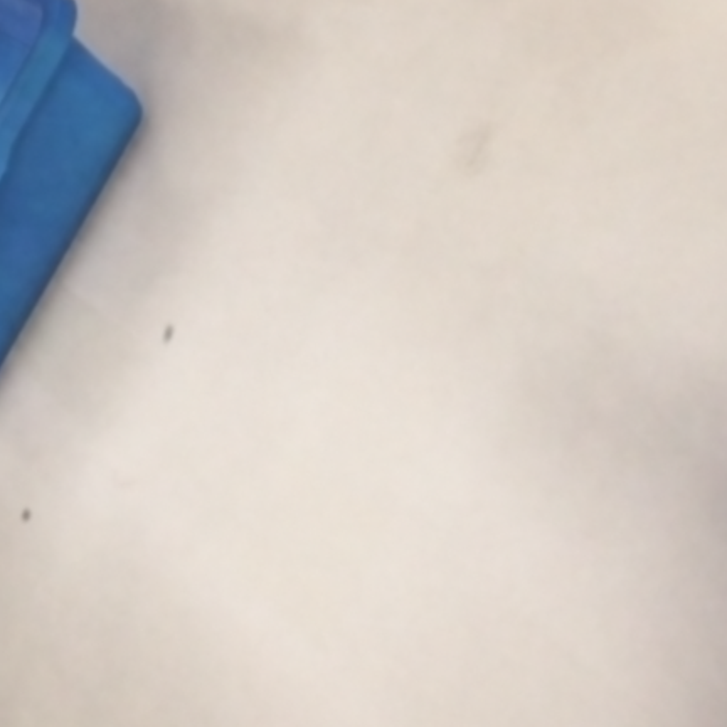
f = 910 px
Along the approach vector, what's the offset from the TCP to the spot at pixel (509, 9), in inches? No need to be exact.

11 inches

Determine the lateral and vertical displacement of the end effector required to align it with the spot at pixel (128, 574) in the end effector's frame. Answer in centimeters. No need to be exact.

left by 8 centimeters and down by 21 centimeters

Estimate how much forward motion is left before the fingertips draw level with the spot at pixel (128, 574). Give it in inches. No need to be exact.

8 inches

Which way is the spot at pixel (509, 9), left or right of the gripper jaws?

right

